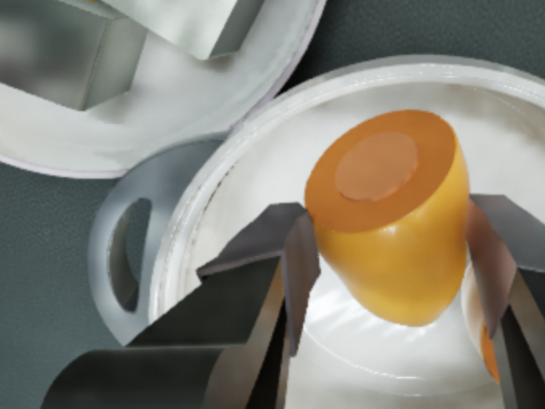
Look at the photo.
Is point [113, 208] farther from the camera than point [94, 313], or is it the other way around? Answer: Point [94, 313].
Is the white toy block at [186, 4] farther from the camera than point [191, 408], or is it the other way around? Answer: The white toy block at [186, 4].
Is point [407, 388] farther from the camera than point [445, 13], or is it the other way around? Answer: Point [407, 388].
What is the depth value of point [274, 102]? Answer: 15.8 centimetres.
